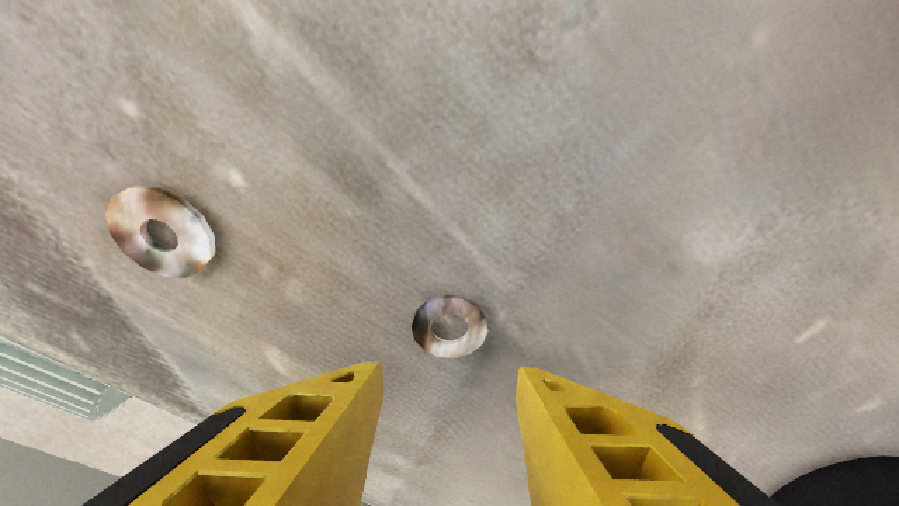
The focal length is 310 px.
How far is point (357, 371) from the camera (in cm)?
8.2
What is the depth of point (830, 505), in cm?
12.7
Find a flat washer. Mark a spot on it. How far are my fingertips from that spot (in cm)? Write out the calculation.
Where the fingertips would meet: at (448, 378), depth: about 9.2 cm
Flat washer: at (427, 314), depth: about 10.3 cm
Forward = object depth - fingertip depth = 10.3 - 9.2 = 1.1 cm
Right of the fingertips: about -0.7 cm
Down from the fingertips: about -1.7 cm
Distance = sqrt(forward^2 + right^2 + down^2) = sqrt(1.1^2 + (-0.7)^2 + (-1.7)^2) = 2.1 cm
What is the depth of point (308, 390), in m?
0.072
